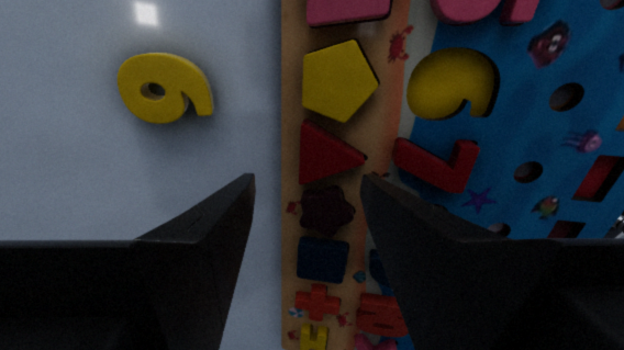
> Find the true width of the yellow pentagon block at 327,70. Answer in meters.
Around 0.032m, I'd say.
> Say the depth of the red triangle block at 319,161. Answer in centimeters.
The red triangle block at 319,161 sits about 13.2cm away.
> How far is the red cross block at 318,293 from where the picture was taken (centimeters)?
Close to 17.8cm.
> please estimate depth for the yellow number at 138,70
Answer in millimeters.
The depth is 106mm.
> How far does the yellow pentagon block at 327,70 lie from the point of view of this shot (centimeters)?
About 11.1cm from the camera.
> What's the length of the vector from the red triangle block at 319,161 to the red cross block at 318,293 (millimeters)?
Straight line: 103mm.
